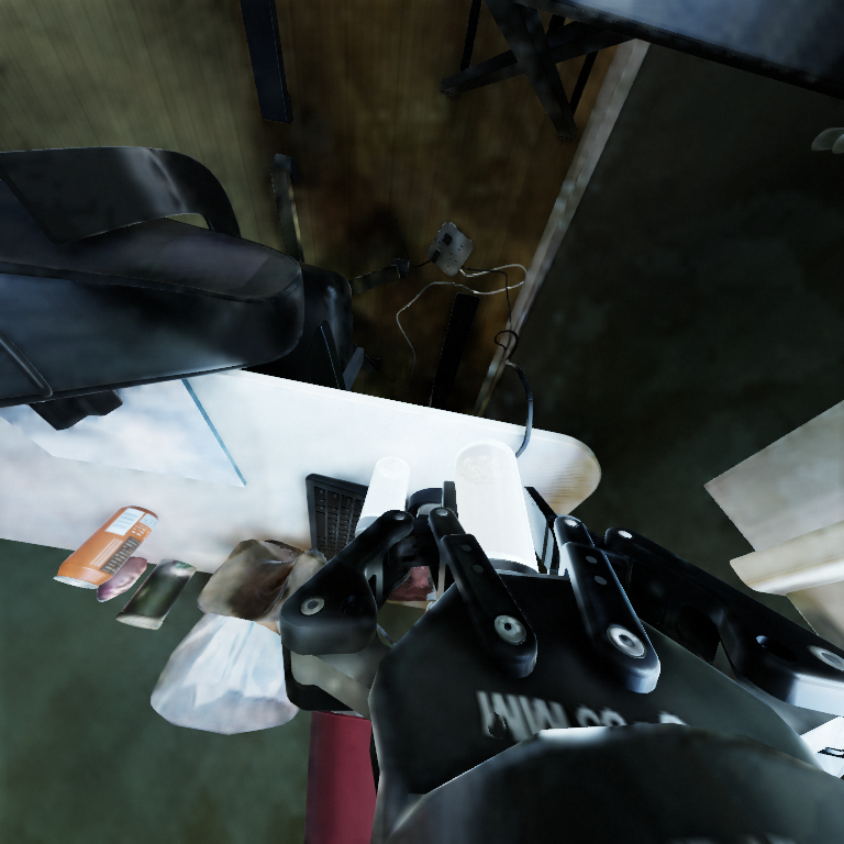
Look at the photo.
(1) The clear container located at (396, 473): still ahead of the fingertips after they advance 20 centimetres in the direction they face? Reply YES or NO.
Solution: NO
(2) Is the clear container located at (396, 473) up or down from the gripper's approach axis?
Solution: You'd move down.
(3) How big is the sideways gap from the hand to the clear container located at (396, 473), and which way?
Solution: It comes to 0.077 metres left.
